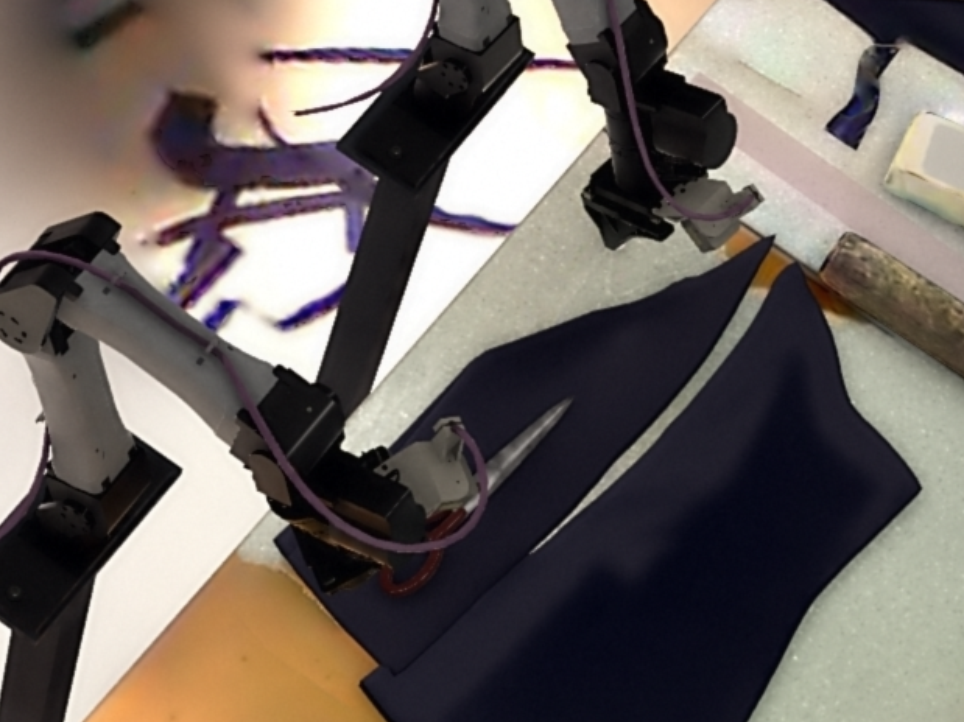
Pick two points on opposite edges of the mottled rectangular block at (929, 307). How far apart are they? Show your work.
Actual size ~ 6.2 cm
Opposite edges: (907, 340), (942, 288)
Apparent size = sqrt((942 - 907)**2 + (340 - 288)**2) = 63 px
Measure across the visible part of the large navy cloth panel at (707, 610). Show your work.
Actual size ~ 23.3 cm
Opposite edges: (597, 496), (772, 676)
Apparent size = sqrt((772 - 597)**2 + (676 - 496)**2) = 251 px
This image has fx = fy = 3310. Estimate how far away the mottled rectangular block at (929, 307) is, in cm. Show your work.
Depth = focal length * actual size / apparent size = 3310 * 6.2 / 63 = 325.7 cm
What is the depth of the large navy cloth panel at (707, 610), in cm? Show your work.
Depth = focal length * actual size / apparent size = 3310 * 23.3 / 251 = 307.3 cm
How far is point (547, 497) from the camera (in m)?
3.129
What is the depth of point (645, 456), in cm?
316.8
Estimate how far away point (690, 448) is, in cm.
317.9
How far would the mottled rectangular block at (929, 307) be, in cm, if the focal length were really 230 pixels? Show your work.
Depth = focal length * actual size / apparent size = 230 * 6.2 / 63 = 22.6 cm
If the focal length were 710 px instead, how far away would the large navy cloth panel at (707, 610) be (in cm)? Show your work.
Depth = focal length * actual size / apparent size = 710 * 23.3 / 251 = 65.9 cm
